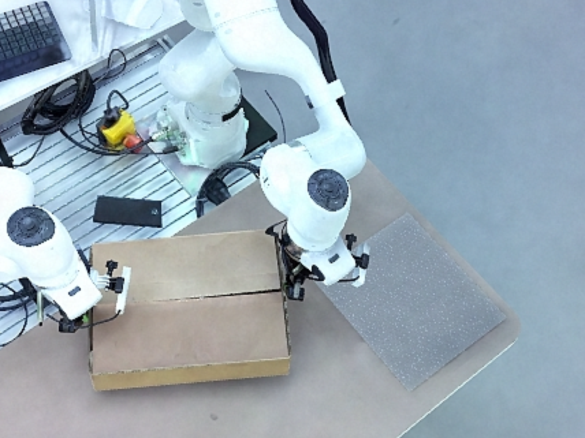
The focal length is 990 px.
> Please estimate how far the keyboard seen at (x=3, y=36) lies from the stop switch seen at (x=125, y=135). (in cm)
roughly 38 cm
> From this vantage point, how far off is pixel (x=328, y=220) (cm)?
roughly 155 cm
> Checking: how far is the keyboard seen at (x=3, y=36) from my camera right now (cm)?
roughly 230 cm
